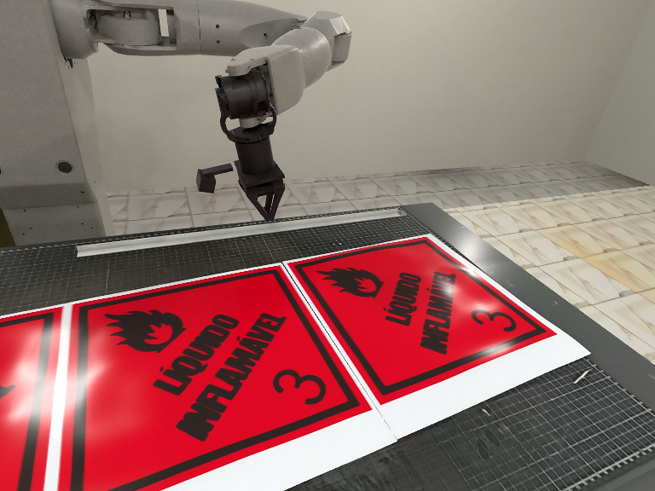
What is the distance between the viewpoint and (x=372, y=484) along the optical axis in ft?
1.182

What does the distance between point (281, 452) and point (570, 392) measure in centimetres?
35.1

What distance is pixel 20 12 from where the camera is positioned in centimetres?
65.4

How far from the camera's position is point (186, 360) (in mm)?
460

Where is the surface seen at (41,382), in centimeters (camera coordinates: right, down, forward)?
(-30.8, 14.7, 42.0)

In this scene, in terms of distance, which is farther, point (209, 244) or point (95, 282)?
point (209, 244)

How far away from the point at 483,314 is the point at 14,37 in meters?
0.895

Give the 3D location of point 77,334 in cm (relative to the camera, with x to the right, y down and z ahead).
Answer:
(-30.7, 10.9, 48.0)

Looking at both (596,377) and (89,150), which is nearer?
(596,377)

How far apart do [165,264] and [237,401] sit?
293 mm

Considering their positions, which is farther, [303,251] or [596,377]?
[303,251]

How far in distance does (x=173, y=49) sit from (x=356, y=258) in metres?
0.606

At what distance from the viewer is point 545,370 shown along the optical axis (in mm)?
493

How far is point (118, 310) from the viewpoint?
0.520 m

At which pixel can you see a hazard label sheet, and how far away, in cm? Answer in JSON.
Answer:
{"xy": [386, 319], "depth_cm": 55.4}

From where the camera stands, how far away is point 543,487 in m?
0.372

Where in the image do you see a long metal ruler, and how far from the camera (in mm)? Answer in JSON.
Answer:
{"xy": [310, 223], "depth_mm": 774}

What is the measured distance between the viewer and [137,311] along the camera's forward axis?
522 millimetres

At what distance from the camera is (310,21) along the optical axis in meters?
0.833
